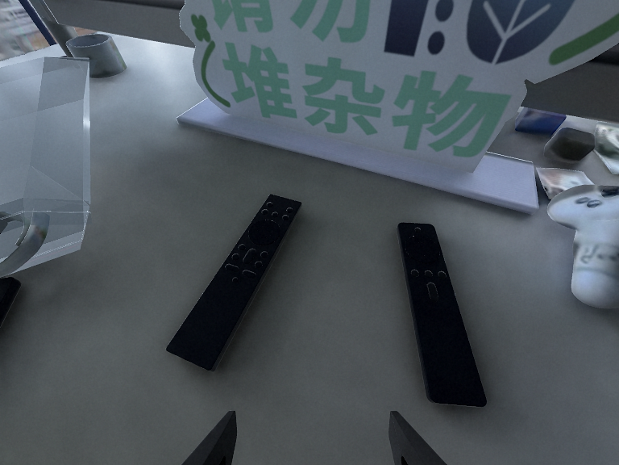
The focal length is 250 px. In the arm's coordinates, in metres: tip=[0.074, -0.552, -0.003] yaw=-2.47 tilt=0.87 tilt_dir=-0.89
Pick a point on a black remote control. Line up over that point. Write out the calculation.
Black remote control: at (447, 360)
Where the gripper would land: (312, 421)
Gap right in the picture ≈ 0.095 m
Gap up in the picture ≈ 0.034 m
Picture right, in the arm's axes = (cos(yaw), sin(yaw)) = (cos(-2.47), sin(-2.47)) = (-0.783, -0.622)
Picture up, in the arm's axes = (-sin(yaw), cos(yaw)) = (0.622, -0.783)
Move = gap right * picture right + gap up * picture up = 0.095 * (-0.783, -0.622) + 0.034 * (0.622, -0.783) = (-0.053, -0.086) m
New position = tip + move = (0.074, -0.552) + (-0.053, -0.086) = (0.021, -0.638) m
Distance to move = sqrt((-0.053)^2 + (-0.086)^2) = 0.101 m
Lined up before moving (within 0.02 m)? 0.101 >= 0.02, so no
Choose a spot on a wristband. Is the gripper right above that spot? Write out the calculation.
Wristband: at (31, 241)
Where the gripper would land: (312, 421)
Gap right in the picture ≈ -0.248 m
Gap up in the picture ≈ 0.125 m
Picture right, in the arm's axes = (cos(yaw), sin(yaw)) = (cos(-2.47), sin(-2.47)) = (-0.783, -0.622)
Picture up, in the arm's axes = (-sin(yaw), cos(yaw)) = (0.622, -0.783)
Move = gap right * picture right + gap up * picture up = -0.248 * (-0.783, -0.622) + 0.125 * (0.622, -0.783) = (0.272, 0.056) m
New position = tip + move = (0.074, -0.552) + (0.272, 0.056) = (0.346, -0.496) m
Distance to move = sqrt(0.272^2 + 0.056^2) = 0.278 m
Lined up (within 0.02 m)? 0.278 >= 0.02, so no
